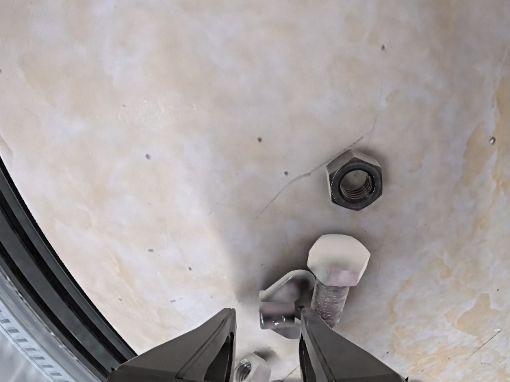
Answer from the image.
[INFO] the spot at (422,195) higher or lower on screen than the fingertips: Higher.
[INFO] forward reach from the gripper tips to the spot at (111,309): 1.9 cm.
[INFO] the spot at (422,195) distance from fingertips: 9.3 cm.
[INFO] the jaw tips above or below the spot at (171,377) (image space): Above.
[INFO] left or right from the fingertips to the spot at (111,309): Left.
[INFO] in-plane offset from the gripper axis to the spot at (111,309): 9.4 cm left and 1.4 cm down.
